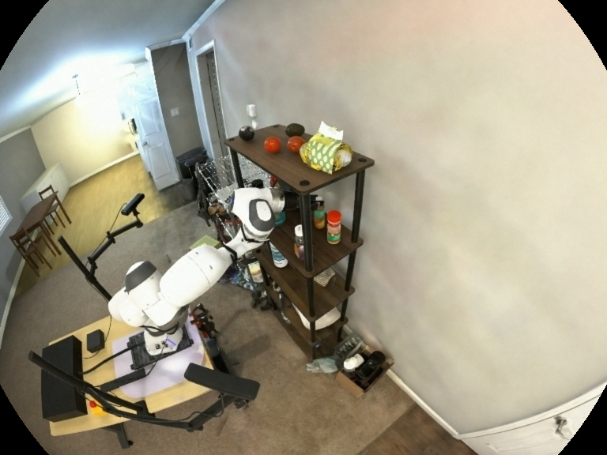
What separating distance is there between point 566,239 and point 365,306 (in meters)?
1.132

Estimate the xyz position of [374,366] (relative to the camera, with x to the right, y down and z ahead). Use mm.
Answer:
(436, 861, 1233)

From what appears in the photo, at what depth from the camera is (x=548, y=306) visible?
40.5cm

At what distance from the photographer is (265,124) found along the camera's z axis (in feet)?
4.736

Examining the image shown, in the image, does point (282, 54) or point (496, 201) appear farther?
point (282, 54)

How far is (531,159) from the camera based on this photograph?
0.370 meters

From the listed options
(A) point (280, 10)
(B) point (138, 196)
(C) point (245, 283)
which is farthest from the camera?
(C) point (245, 283)

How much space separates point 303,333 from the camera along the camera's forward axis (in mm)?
1332

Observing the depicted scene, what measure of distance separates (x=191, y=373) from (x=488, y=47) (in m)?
1.032

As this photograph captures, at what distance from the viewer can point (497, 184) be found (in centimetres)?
48.3

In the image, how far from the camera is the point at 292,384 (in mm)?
1391

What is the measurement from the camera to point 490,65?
350 mm

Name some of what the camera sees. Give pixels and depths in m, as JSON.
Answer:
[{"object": "pale green plastic bag", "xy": [323, 366], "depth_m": 1.433}]

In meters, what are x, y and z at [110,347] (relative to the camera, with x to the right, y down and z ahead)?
(-1.074, 0.665, 0.874)

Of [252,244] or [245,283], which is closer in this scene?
[252,244]

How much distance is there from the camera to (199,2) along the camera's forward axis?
1.099m

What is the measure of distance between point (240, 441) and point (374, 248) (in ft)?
4.901

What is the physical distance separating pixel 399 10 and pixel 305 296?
1250 millimetres
